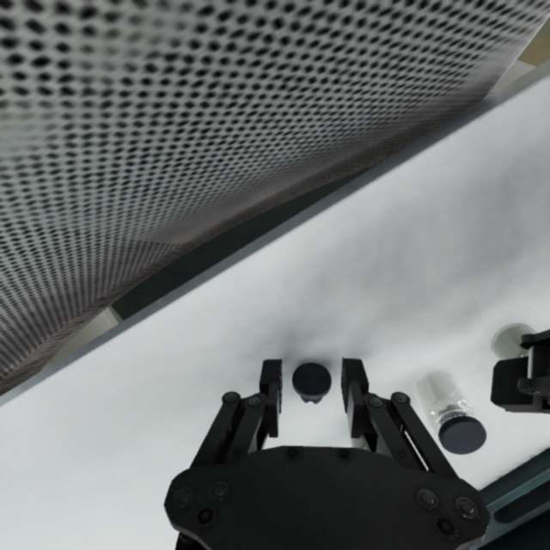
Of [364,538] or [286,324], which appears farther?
[286,324]

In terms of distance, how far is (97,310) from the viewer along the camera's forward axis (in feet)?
0.889

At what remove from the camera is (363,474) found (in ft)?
0.351

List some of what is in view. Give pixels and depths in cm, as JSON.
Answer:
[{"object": "dark rubber stopper", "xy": [319, 377], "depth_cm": 17.1}, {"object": "clear glass vial", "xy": [437, 403], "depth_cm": 16.0}]

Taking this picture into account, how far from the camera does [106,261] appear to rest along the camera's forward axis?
0.185m

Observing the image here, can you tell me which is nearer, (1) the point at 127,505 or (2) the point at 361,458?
(2) the point at 361,458

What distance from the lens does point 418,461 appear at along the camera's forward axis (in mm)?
131

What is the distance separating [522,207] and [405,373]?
92 mm

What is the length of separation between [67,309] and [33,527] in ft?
0.506

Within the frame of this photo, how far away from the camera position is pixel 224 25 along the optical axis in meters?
0.072

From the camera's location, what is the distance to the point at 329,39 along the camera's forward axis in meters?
0.085

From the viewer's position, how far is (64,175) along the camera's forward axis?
10.4 centimetres

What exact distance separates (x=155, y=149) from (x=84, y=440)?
7.30 inches

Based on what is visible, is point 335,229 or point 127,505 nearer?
point 335,229

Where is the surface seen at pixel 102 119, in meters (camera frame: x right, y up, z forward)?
(-0.043, 0.039, 0.088)

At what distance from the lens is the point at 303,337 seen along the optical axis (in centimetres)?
17.5

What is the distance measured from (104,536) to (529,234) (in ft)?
1.020

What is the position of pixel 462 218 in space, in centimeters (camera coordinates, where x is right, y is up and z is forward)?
(7.9, 2.4, 14.9)
